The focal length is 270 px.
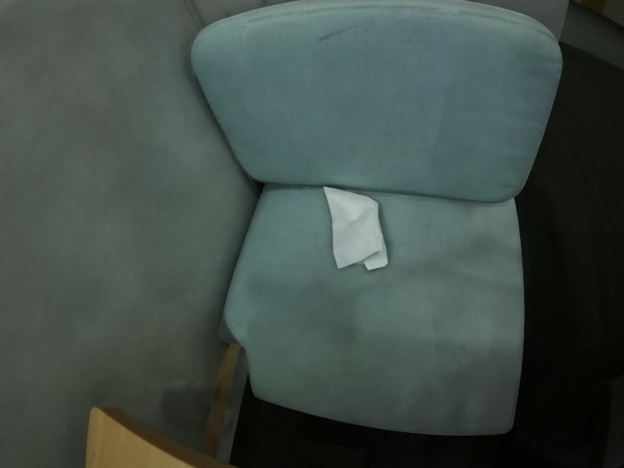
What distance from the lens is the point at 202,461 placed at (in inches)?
6.49

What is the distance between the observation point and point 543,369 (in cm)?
66.8

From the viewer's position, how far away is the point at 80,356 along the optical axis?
0.24 m

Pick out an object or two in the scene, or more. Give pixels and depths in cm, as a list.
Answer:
- white napkin (361, 238): 49.7 cm

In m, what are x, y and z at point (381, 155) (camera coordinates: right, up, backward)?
(0.123, 0.139, -0.461)

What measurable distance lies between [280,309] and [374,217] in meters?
0.25

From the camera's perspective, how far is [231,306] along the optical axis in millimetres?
529

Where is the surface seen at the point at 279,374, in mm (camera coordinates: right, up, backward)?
(-58, -254, -448)

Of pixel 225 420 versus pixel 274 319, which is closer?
pixel 274 319

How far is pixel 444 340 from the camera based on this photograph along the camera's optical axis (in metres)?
0.41

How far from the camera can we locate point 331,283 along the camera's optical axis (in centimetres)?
50.4

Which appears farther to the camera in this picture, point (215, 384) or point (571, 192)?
point (571, 192)

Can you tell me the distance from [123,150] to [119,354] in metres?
0.29

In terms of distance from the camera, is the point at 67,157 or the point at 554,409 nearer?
the point at 67,157

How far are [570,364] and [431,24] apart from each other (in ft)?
3.97

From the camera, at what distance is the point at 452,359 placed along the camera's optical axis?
392mm

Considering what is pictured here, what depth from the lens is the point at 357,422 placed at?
39.1 cm

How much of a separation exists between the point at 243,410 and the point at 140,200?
837mm
